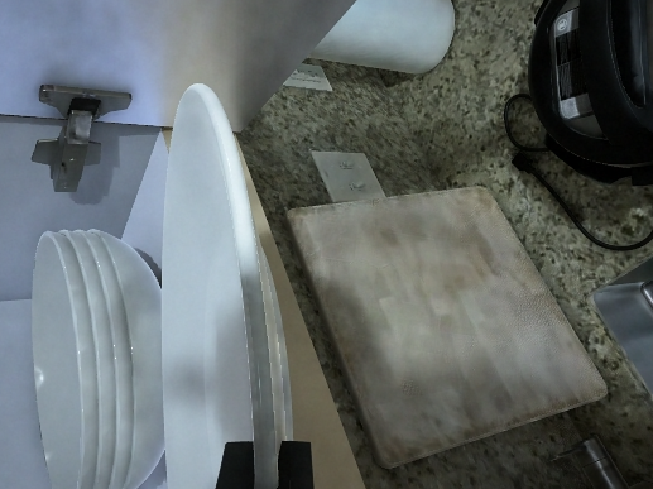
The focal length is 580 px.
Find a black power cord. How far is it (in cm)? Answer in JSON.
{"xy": [521, 161], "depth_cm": 91.5}
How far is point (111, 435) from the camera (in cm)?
38.1
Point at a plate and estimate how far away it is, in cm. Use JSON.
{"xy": [217, 263], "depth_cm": 23.0}
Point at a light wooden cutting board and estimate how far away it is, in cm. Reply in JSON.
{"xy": [409, 269], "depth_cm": 84.8}
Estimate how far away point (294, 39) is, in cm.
38.1
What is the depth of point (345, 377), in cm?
74.1
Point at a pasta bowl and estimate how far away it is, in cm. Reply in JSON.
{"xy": [77, 430], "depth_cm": 52.1}
